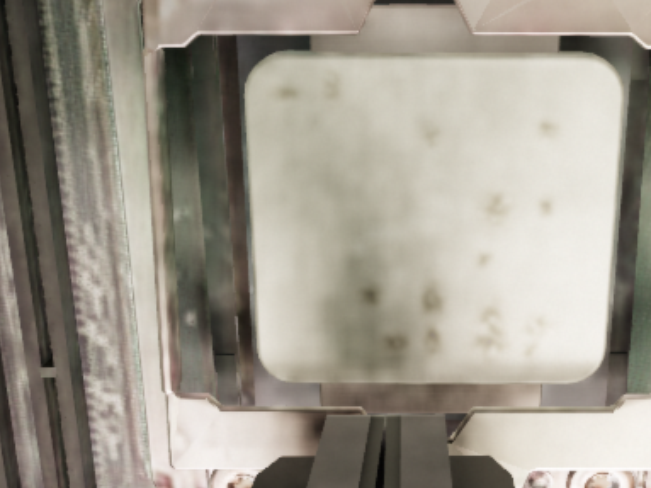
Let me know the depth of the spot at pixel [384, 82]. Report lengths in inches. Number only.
4.6
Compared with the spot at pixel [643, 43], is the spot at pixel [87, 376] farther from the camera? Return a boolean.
true
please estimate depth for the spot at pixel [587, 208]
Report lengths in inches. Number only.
4.7
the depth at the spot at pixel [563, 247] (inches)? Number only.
4.7
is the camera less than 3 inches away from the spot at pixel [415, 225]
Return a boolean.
false
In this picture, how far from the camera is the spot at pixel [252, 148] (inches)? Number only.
4.7
